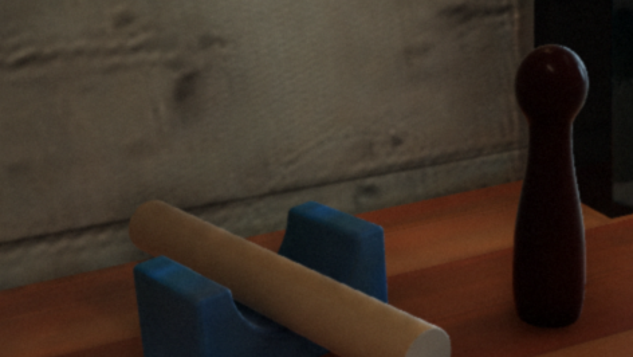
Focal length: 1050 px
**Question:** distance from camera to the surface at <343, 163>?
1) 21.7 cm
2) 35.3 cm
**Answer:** 2)

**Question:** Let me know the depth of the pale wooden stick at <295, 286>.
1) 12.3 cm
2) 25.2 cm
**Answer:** 2)

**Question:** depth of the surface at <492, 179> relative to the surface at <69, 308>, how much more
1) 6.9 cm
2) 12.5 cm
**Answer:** 1)

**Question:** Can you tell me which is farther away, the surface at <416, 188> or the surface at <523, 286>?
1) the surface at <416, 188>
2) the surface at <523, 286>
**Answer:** 1)

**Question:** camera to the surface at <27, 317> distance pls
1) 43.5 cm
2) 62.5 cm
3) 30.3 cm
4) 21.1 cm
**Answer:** 3)

